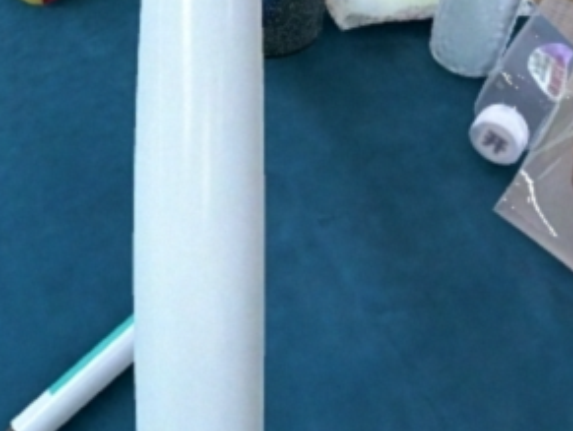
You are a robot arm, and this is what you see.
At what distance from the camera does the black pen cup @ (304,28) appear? 337 millimetres
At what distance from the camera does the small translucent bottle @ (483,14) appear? 306 millimetres
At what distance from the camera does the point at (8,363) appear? 230 millimetres
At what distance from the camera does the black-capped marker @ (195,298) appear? 56 millimetres
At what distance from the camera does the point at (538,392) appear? 240 millimetres
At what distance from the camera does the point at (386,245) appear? 278 millimetres
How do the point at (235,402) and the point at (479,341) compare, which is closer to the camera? the point at (235,402)
